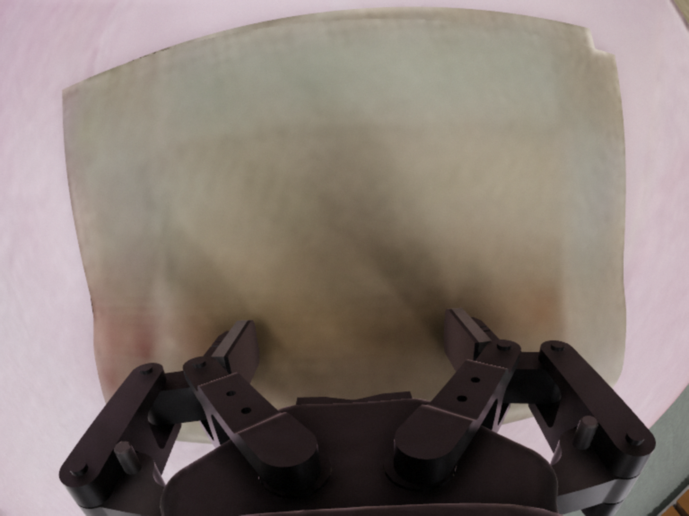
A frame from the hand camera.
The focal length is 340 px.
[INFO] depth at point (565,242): 5.8 inches
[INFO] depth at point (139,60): 5.0 inches
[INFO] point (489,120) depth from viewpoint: 5.3 inches
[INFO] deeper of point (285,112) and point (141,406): point (285,112)
